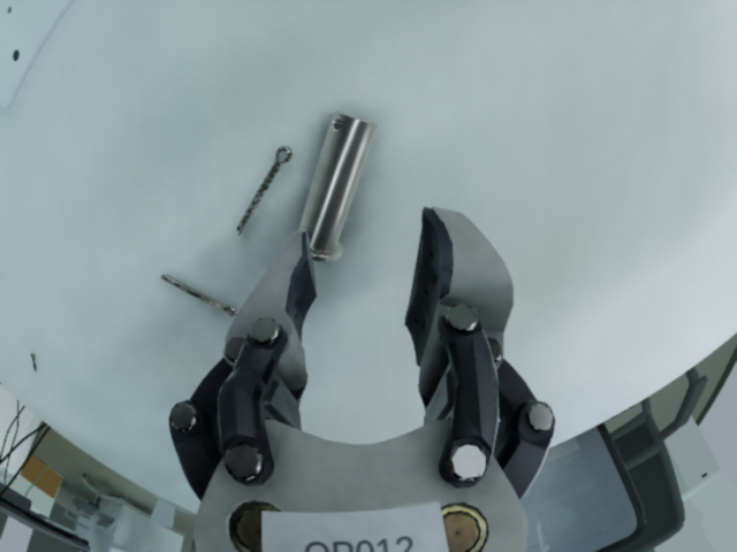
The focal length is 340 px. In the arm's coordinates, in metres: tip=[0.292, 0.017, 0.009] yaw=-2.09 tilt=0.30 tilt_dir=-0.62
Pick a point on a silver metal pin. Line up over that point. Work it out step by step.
Silver metal pin: at (337, 173)
Spot straight below the gripper: (360, 196)
Gap right in the picture ≈ -0.010 m
Gap up in the picture ≈ 0.019 m
Picture right, in the arm's axes = (cos(yaw), sin(yaw)) = (cos(-2.09), sin(-2.09)) = (-0.496, -0.868)
Picture up, in the arm's axes = (-sin(yaw), cos(yaw)) = (0.868, -0.496)
Move = gap right × picture right + gap up × picture up = -0.010 × (-0.496, -0.868) + 0.019 × (0.868, -0.496) = (0.021, -0.001) m
Goal = tip + move = (0.292, 0.017) + (0.021, -0.001) = (0.313, 0.016) m
Length of the move = √(0.021² + (-0.001)²) = 0.021 m
Lined up already (within 0.02 m)? 0.021 ≥ 0.02, so no
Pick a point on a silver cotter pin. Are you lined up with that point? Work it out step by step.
Silver cotter pin: at (223, 308)
Spot straight below the gripper: (360, 196)
Gap right in the picture ≈ -0.087 m
Gap up in the picture ≈ -0.066 m
Picture right, in the arm's axes = (cos(yaw), sin(yaw)) = (cos(-2.09), sin(-2.09)) = (-0.496, -0.868)
Picture up, in the arm's axes = (-sin(yaw), cos(yaw)) = (0.868, -0.496)
Move = gap right × picture right + gap up × picture up = -0.087 × (-0.496, -0.868) + (-0.066) × (0.868, -0.496) = (-0.014, 0.108) m
Goal = tip + move = (0.292, 0.017) + (-0.014, 0.108) = (0.278, 0.125) m
Length of the move = √((-0.014)² + 0.108²) = 0.109 m
Lined up (within 0.02 m)? 0.109 ≥ 0.02, so no
